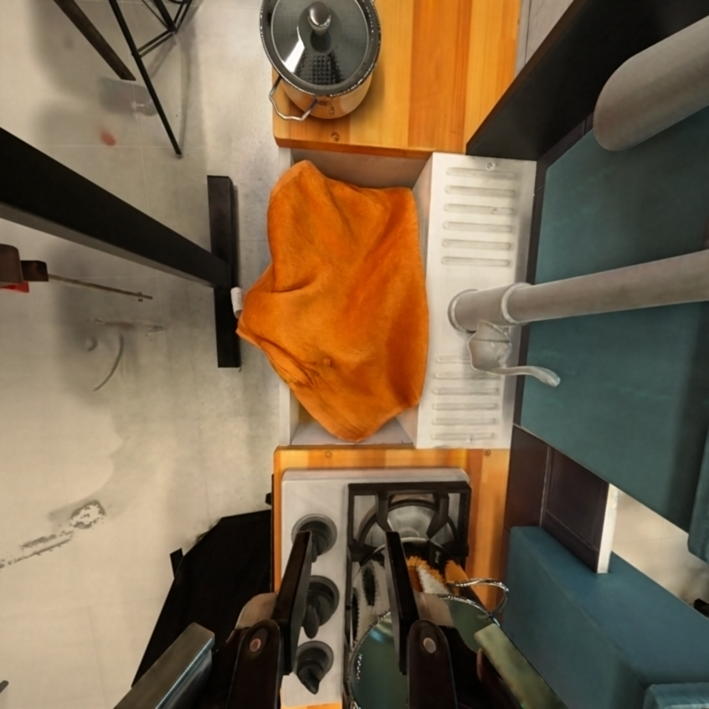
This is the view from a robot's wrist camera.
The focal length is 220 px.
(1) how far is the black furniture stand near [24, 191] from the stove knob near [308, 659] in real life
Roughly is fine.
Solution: 62 cm
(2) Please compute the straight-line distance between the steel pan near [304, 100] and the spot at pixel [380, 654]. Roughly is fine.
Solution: 53 cm
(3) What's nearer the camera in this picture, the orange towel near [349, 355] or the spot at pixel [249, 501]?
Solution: the orange towel near [349, 355]
